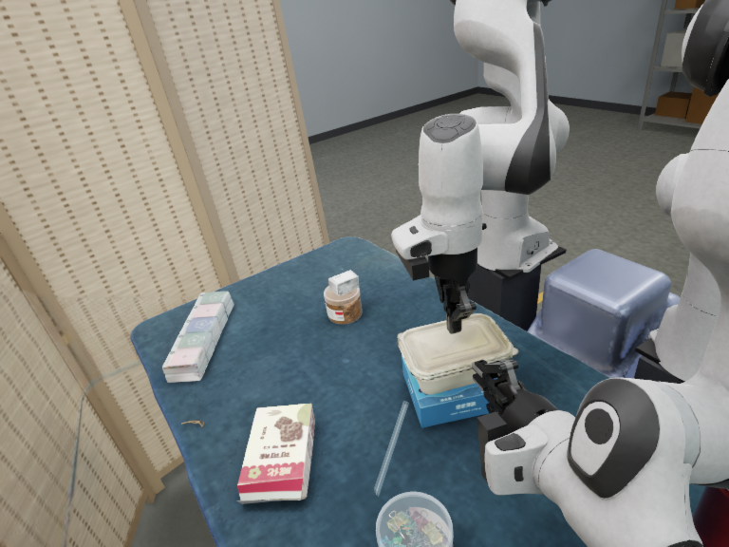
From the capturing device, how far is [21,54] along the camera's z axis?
103.2 centimetres

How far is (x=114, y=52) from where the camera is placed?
3.771 feet

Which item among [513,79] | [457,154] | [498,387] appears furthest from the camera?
[513,79]

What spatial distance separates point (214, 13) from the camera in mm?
1319

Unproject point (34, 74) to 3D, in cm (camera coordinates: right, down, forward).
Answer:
(-74.5, -44.9, 105.9)

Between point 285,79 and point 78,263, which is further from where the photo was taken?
point 285,79

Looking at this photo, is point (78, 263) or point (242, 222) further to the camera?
point (242, 222)

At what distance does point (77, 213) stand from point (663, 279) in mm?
1426

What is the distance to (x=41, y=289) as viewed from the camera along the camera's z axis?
1.195 metres

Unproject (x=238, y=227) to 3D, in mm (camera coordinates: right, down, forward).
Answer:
(-419, -153, 1561)

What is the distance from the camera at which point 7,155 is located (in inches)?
42.12

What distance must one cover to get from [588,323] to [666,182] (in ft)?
1.371

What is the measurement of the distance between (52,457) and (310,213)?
1112 millimetres

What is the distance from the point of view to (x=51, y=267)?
1.201m

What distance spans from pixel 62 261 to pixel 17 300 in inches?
5.44

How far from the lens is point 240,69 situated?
1.429m

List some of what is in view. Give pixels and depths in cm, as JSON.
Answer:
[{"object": "small white box", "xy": [340, 283], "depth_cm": 104.9}, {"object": "clear straw", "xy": [380, 478], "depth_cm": 72.9}]

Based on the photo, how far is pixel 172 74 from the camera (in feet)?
4.140
